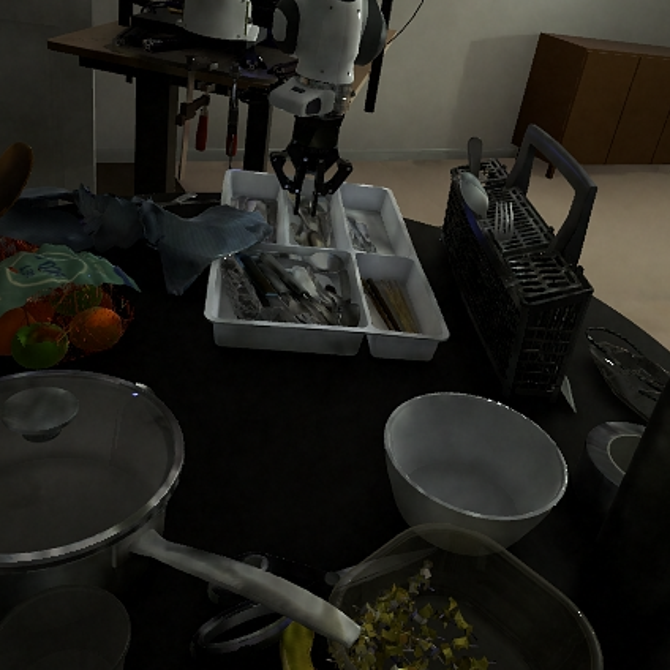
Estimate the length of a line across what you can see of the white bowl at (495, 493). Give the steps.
Physical size ≈ 15.5 cm
Edges: (385, 448), (565, 488)
Size in the image = √((565 − 385)² + (488 − 448)²) = 184 px
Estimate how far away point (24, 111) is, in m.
2.06
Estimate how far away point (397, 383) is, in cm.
83.3
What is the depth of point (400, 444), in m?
0.67
